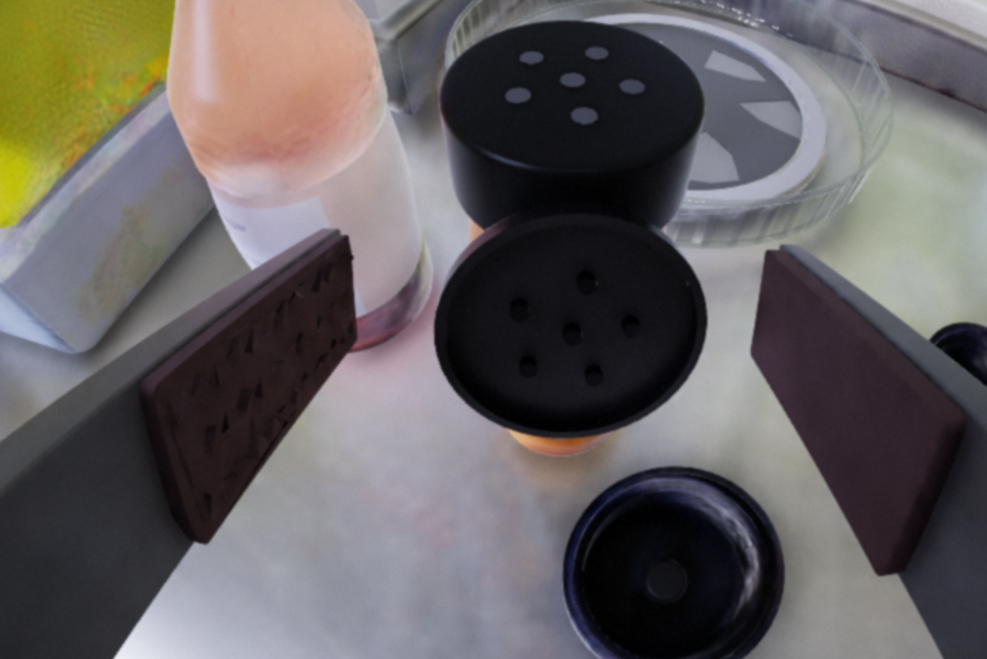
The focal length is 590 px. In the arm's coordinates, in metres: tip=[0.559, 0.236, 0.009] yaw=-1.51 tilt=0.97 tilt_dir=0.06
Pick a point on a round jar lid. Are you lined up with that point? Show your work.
Round jar lid: pixel (640, 584)
Spot straight below the gripper: (553, 465)
Error right in the image ≈ 0.024 m
Error up in the image ≈ -0.036 m
Image right, in the arm's axes = (cos(yaw), sin(yaw)) = (cos(-1.51), sin(-1.51)) = (0.061, -0.998)
Image up, in the arm's axes = (-sin(yaw), cos(yaw)) = (0.998, 0.061)
Move = error right × image right + error up × image up = 0.024 × (0.061, -0.998) + (-0.036) × (0.998, 0.061) = (-0.034, -0.026) m
New position = tip + move = (0.559, 0.236) + (-0.034, -0.026) = (0.525, 0.210) m
Distance to move = √((-0.034)² + (-0.026)²) = 0.043 m
Lined up (within 0.02 m)? 0.043 ≥ 0.02, so no
